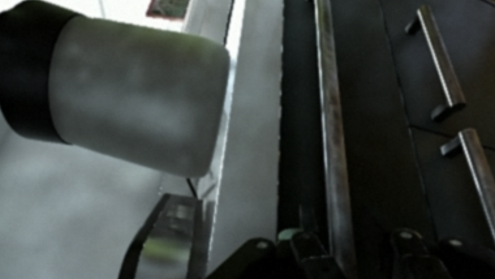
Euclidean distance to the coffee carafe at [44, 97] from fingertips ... 10.0 in
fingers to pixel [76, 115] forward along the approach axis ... 3.7 in
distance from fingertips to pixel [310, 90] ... 5.8 in
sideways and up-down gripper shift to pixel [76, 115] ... Left by 8.3 in; up by 2.1 in
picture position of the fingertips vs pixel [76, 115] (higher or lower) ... Lower
